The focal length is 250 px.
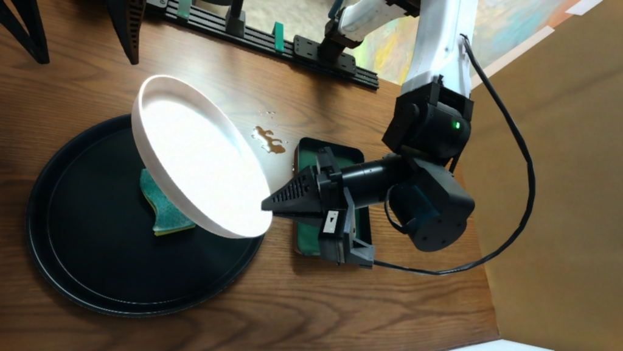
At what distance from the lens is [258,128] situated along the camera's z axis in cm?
59.1

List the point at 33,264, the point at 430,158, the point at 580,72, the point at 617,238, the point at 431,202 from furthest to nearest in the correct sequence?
the point at 580,72, the point at 617,238, the point at 33,264, the point at 430,158, the point at 431,202

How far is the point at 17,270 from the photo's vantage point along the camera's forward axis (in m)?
0.354

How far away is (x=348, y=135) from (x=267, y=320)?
49.0 cm

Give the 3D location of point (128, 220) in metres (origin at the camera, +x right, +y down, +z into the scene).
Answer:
(-0.311, 0.077, 0.425)

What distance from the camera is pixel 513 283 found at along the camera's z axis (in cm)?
70.2

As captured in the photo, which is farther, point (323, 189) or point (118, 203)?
point (118, 203)

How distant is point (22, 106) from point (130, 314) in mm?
389

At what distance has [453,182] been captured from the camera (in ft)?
0.851

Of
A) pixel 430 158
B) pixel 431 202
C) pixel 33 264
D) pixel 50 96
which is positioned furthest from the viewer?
pixel 50 96

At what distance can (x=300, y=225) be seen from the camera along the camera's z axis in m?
0.544

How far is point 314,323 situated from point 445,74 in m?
0.491

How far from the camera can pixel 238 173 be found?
32.3 cm

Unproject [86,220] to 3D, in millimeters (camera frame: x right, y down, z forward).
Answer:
(-362, 72, 401)

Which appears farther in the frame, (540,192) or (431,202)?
(540,192)

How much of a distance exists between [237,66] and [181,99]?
1.281 feet

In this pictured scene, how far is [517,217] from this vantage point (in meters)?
0.714

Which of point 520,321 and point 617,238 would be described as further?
point 520,321

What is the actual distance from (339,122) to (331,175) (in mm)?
467

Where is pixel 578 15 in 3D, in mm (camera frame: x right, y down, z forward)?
(698, -417, 650)

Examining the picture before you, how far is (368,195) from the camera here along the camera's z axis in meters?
0.302

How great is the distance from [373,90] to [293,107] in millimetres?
315

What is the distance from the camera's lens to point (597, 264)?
0.564m
